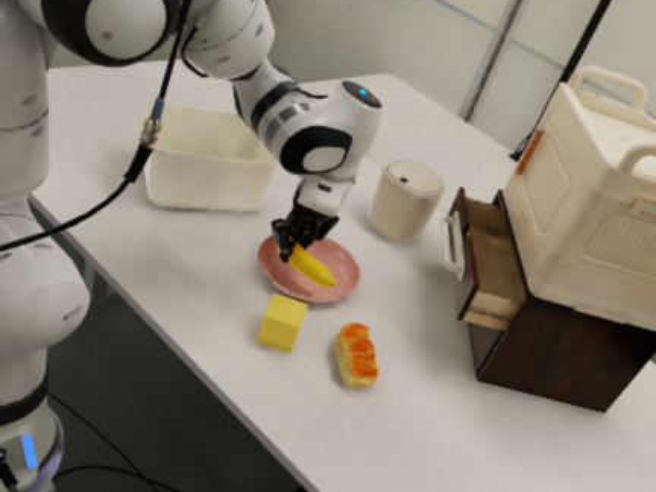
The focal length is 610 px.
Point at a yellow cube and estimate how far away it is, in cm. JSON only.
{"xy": [272, 327], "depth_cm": 97.8}
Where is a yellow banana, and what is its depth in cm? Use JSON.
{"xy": [298, 261], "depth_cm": 109.4}
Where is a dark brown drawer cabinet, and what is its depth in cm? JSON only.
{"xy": [523, 331], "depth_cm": 103.1}
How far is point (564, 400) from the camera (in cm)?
112.8
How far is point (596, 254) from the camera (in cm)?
94.5
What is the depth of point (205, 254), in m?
1.128
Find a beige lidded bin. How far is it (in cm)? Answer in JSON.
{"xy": [397, 196], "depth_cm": 130.9}
